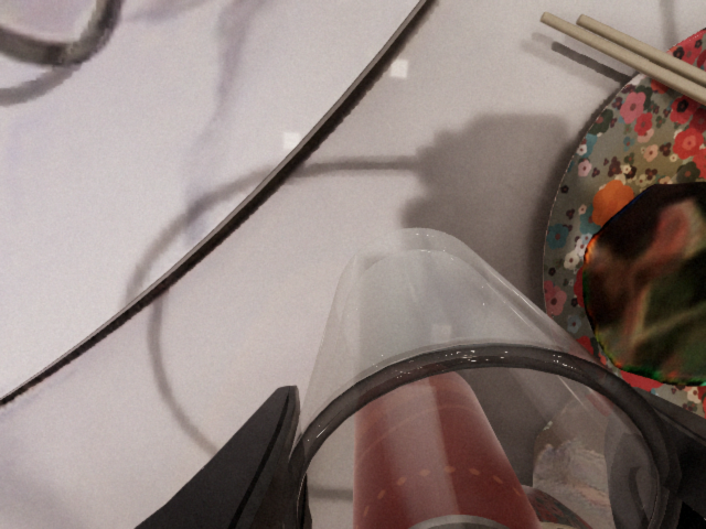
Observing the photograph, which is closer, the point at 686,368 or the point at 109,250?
the point at 109,250

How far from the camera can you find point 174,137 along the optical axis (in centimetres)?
20.2

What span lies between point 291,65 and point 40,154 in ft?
0.369

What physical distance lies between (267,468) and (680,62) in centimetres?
22.9

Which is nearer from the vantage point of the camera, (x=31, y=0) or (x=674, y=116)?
(x=31, y=0)

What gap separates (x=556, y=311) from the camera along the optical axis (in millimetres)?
225

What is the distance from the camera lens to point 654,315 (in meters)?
0.228

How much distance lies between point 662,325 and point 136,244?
244 millimetres

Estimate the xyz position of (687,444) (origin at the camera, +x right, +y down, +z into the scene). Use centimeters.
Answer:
(4.2, 2.3, 6.1)

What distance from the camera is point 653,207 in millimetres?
219

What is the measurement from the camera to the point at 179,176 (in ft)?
0.674

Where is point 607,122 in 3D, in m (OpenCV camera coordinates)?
(0.109, -0.061, 0.208)

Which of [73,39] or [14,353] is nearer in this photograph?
[73,39]

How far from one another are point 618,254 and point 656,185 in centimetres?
3.5

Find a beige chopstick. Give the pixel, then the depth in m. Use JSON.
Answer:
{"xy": [670, 60], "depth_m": 0.198}

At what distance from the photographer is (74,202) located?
20.8 cm

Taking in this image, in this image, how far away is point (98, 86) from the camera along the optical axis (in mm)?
198

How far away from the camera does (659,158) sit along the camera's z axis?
0.225 meters
